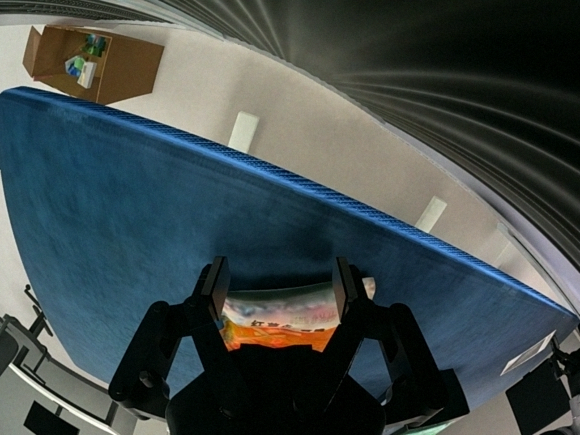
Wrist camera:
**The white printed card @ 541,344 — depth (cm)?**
30.2 cm

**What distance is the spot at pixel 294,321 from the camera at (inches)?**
6.7 in

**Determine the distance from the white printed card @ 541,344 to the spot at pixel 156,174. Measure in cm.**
72.1 cm

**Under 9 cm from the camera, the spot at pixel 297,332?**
No

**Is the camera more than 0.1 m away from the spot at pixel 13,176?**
Yes

